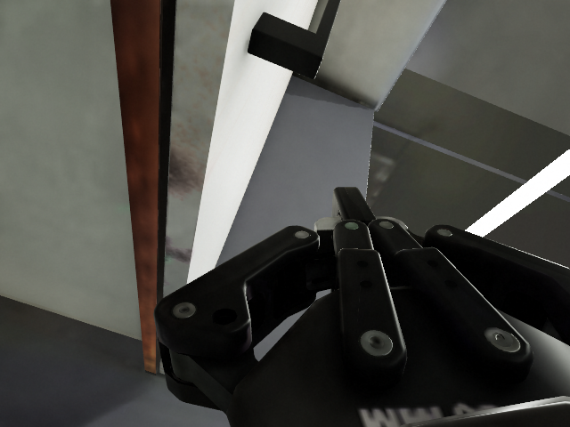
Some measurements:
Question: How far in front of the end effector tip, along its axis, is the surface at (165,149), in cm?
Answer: 2.1 centimeters

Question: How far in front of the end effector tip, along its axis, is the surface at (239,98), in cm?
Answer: 5.1 centimeters

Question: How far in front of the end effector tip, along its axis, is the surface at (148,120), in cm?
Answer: 0.8 centimeters

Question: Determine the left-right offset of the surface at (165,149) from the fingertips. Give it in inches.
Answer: 3.4 inches left

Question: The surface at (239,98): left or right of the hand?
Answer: left

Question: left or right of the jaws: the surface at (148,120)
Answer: left

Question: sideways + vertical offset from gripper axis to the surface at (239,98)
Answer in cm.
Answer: 5.0 centimeters left; 4.3 centimeters up

